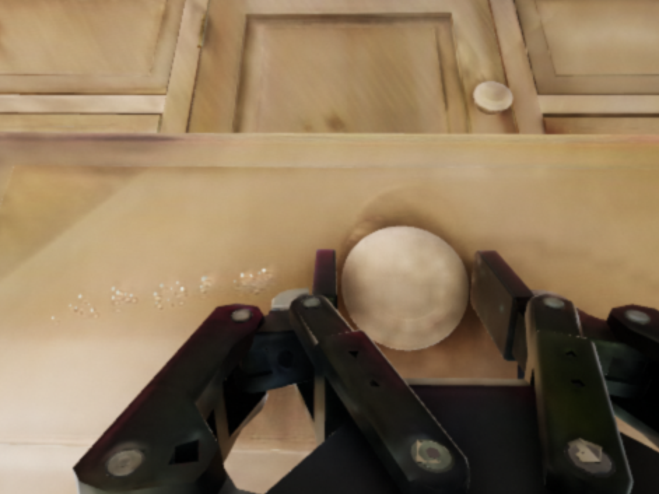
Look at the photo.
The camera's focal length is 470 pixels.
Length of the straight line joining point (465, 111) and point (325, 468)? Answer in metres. 0.549 m
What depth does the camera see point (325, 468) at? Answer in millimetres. 81 mm
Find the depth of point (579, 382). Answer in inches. 3.6 in
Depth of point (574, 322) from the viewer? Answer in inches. 4.6 in
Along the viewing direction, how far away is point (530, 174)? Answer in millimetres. 203 mm
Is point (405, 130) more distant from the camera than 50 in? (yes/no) no
